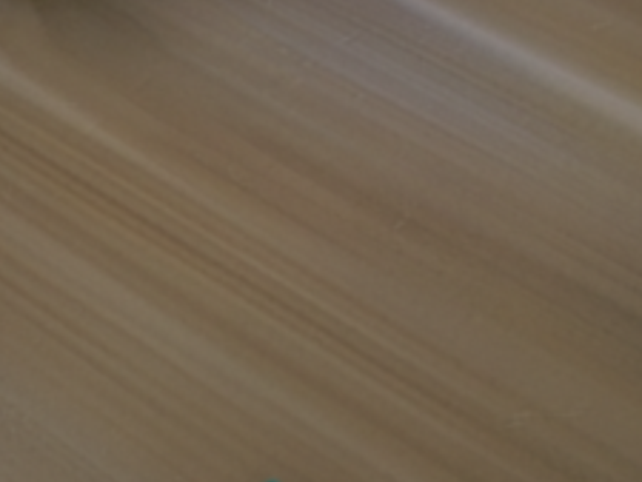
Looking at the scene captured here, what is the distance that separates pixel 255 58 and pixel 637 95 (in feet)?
0.468

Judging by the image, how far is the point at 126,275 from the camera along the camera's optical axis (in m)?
0.802

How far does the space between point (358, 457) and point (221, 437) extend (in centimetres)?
4.7

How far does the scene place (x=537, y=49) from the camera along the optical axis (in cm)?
82.0

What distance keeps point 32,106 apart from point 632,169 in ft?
0.746

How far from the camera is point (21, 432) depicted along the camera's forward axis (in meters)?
0.769

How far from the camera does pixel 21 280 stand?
0.813 metres

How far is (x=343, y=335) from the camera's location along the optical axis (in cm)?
76.0

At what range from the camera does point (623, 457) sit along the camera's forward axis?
27.60 inches

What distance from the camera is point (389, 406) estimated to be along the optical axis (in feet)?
2.416

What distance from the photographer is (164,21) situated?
34.65 inches

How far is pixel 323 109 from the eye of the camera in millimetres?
828

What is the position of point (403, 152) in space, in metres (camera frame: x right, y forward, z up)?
(0.028, 0.805, 0.030)

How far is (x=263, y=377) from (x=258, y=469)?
0.035 meters

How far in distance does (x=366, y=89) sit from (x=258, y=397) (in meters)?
0.132

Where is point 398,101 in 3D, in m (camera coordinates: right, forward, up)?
(0.026, 0.821, 0.048)

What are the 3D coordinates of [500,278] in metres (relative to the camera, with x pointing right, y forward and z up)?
(0.057, 0.758, -0.012)
